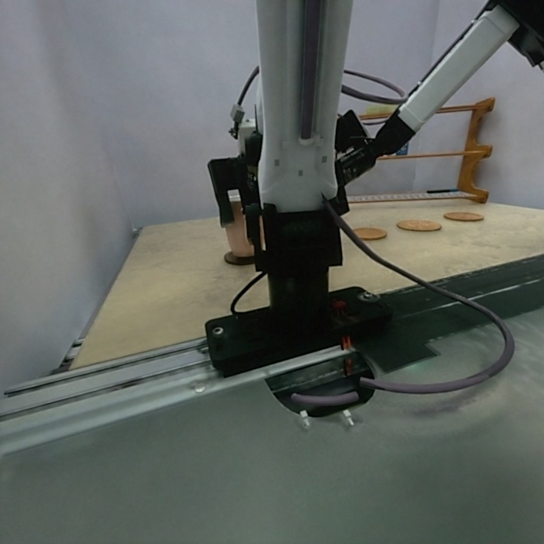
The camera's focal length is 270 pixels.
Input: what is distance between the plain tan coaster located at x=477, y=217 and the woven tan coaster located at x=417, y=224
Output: 6.9 in
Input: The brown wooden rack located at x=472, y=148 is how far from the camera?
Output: 36.3 in
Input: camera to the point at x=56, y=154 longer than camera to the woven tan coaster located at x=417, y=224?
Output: no
